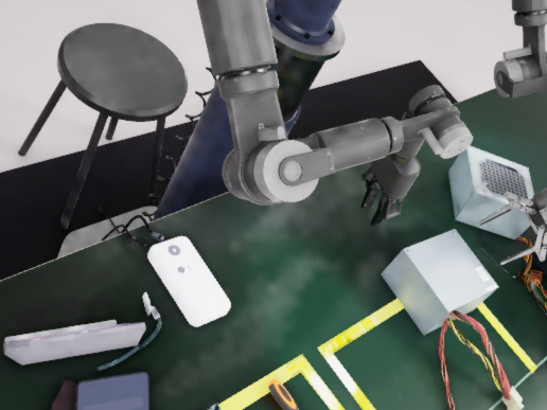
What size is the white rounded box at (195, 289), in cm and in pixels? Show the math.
Actual size ≈ 15.3 cm
Opposite edges: (164, 241), (214, 319)
Apparent size = √((214 − 164)² + (319 − 241)²) = 93 px
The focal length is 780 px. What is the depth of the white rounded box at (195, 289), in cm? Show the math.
Distance = focal length × actual size ÷ apparent size = 780 × 15.3 ÷ 93 = 128.3 cm
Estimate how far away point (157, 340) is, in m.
1.178
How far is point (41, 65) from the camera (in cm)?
242.9
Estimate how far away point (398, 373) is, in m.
1.343
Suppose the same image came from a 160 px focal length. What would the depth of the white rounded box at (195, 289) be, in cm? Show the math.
Distance = focal length × actual size ÷ apparent size = 160 × 15.3 ÷ 93 = 26.3 cm
